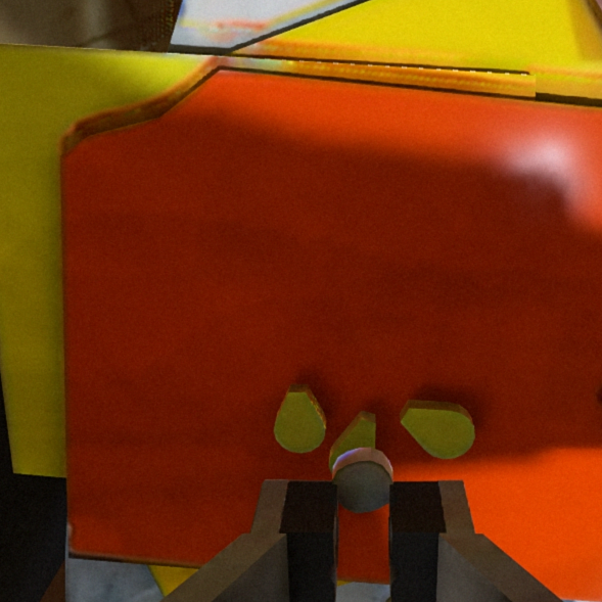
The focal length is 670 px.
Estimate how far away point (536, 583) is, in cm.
10.3
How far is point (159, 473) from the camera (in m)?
0.17
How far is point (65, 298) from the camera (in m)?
0.15
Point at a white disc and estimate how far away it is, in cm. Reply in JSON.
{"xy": [373, 471], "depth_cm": 12.7}
